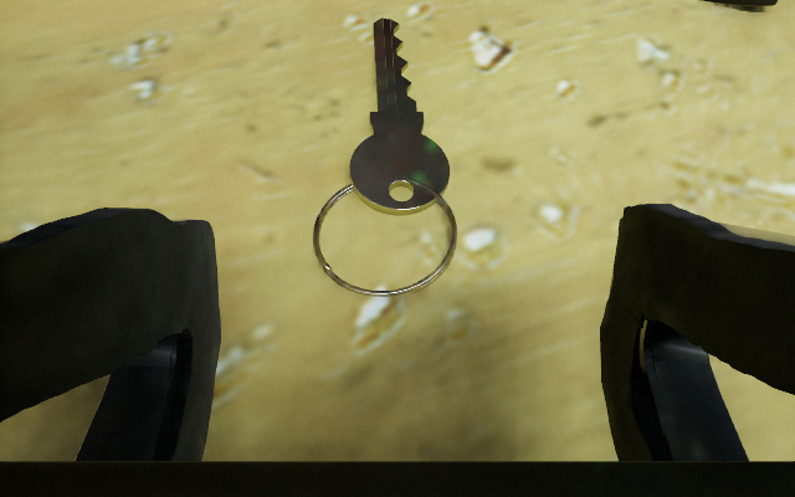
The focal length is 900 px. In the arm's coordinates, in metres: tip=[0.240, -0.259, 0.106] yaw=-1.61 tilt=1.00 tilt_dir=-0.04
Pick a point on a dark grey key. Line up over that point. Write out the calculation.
Dark grey key: at (383, 155)
Where the gripper would land: (406, 368)
Error right in the image: about -0.002 m
Error up in the image: about 0.036 m
Image right, in the arm's axes = (cos(yaw), sin(yaw)) = (cos(-1.61), sin(-1.61)) = (-0.039, -0.999)
Image up, in the arm's axes = (-sin(yaw), cos(yaw)) = (0.999, -0.039)
Move = error right * image right + error up * image up = -0.002 * (-0.039, -0.999) + 0.036 * (0.999, -0.039) = (0.036, 0.001) m
New position = tip + move = (0.240, -0.259) + (0.036, 0.001) = (0.276, -0.258) m
Distance to move = sqrt(0.036^2 + 0.001^2) = 0.036 m
Already lined up (within 0.02 m)? 0.036 >= 0.02, so no
